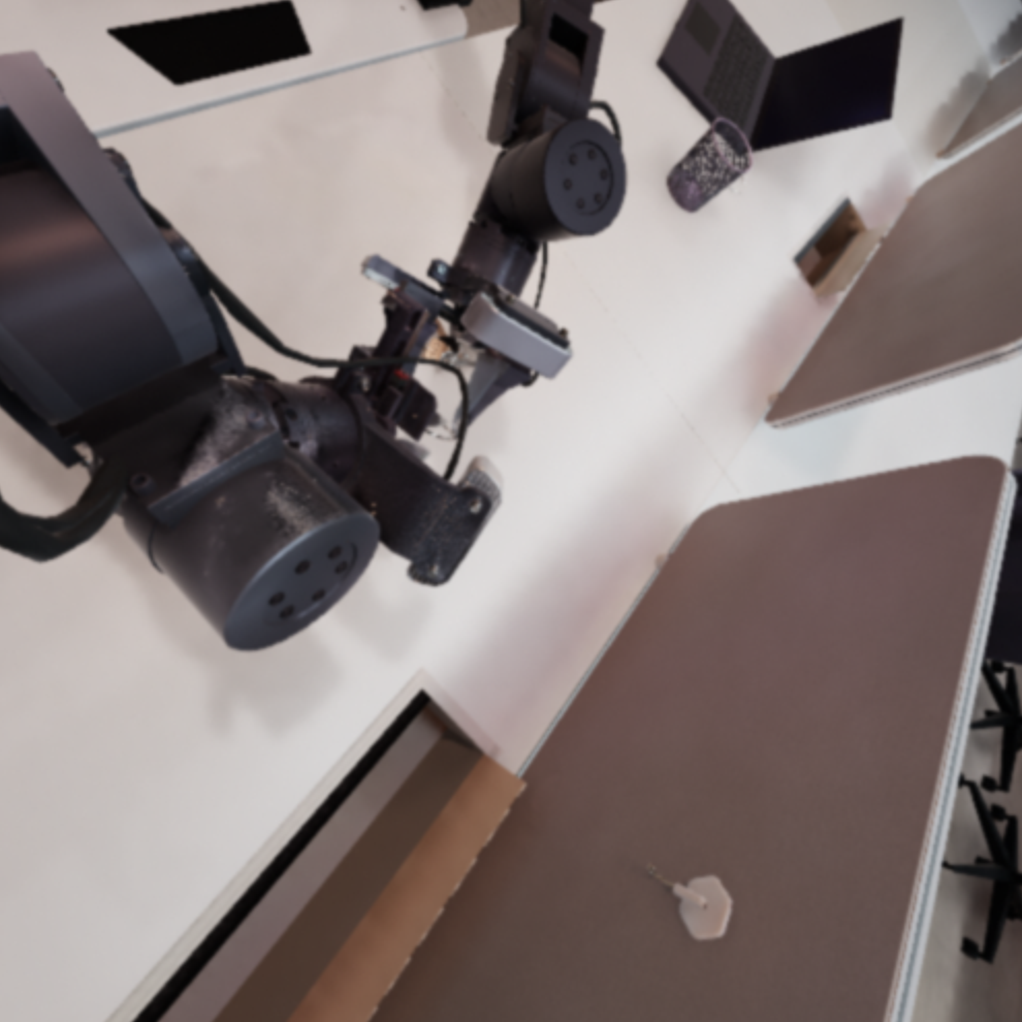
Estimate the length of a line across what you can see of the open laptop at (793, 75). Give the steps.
Real size ≈ 40.4 cm
Endpoints: (665, 46), (893, 99)
Size in pixels = √((893 − 665)² + (99 − 46)²) = 234 px
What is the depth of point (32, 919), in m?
0.321
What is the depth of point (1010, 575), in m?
1.447
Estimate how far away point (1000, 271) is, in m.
0.651
